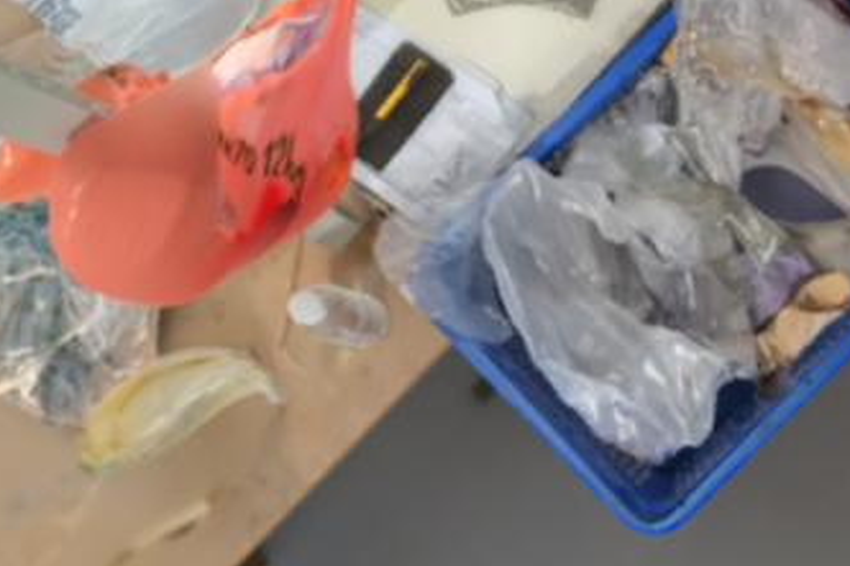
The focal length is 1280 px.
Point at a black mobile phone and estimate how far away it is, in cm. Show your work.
Location: (421, 96)
Edge pixels: (367, 87), (419, 125)
Span in the image = √((419 − 367)² + (125 − 87)²) = 64 px
True span ≈ 7.9 cm
Depth = focal length × true span / span in the image = 1280 × 7.9 / 64 = 158.0 cm
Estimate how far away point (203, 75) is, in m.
0.916
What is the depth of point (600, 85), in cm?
145.0
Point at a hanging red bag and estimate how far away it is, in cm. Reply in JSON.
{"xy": [249, 190], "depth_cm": 93.1}
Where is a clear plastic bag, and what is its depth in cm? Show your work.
Location: (441, 283)
Edge pixels: (382, 266), (486, 259)
Span in the image = √((486 − 382)² + (266 − 259)²) = 104 px
True span ≈ 11.5 cm
Depth = focal length × true span / span in the image = 1280 × 11.5 / 104 = 141.5 cm
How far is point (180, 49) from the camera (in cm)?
150.4
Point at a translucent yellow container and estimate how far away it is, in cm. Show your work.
Location: (190, 395)
Edge pixels: (74, 443), (257, 363)
Span in the image = √((257 − 74)² + (443 − 363)²) = 200 px
True span ≈ 20.9 cm
Depth = focal length × true span / span in the image = 1280 × 20.9 / 200 = 133.8 cm
